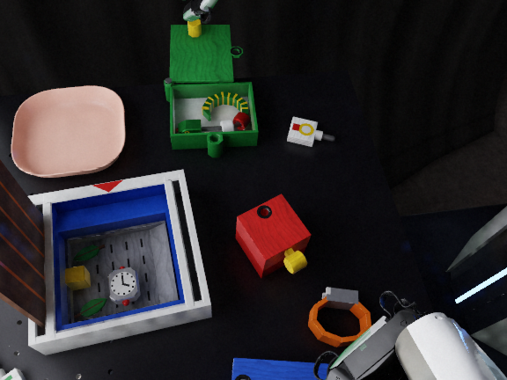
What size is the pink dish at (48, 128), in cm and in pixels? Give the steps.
Actual size ≈ 13.3 cm
Edge pixels: (12, 137), (124, 126)
Size in pixels = √((124 - 12)² + (137 - 126)²) = 113 px
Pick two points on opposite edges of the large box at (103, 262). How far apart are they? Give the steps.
Actual size ≈ 15.1 cm
Edge pixels: (44, 274), (198, 243)
Size in pixels = √((198 - 44)² + (274 - 243)²) = 157 px
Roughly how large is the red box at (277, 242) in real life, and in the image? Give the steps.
Actual size ≈ 8.0 cm
Edge pixels: (254, 207), (296, 272)
Size in pixels = √((296 - 254)² + (272 - 207)²) = 77 px
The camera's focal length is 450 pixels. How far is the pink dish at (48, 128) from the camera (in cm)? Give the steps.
Depth = focal length × actual size / size in pixels = 450 × 13.3 / 113 = 53.0 cm
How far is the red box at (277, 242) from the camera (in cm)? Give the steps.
Depth = focal length × actual size / size in pixels = 450 × 8.0 / 77 = 46.8 cm
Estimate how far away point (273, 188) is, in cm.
55.0
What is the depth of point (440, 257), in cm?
105.8
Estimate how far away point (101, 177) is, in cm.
54.6
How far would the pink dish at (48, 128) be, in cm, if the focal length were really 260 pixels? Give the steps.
Depth = focal length × actual size / size in pixels = 260 × 13.3 / 113 = 30.6 cm
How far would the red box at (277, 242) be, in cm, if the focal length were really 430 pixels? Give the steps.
Depth = focal length × actual size / size in pixels = 430 × 8.0 / 77 = 44.7 cm
